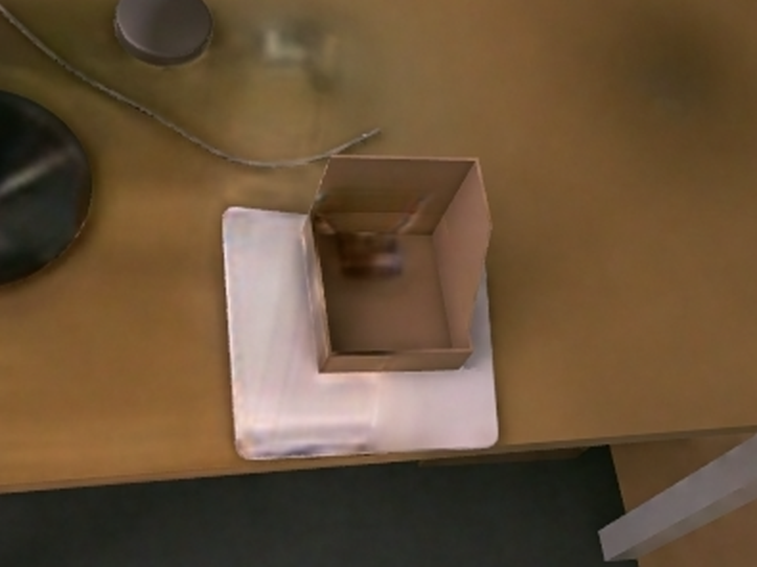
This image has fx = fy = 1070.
Q1. Let's figure out how wide the open cardboard box at (x=412, y=292) is. (Unit: inches) Number only.
A1. 6.4

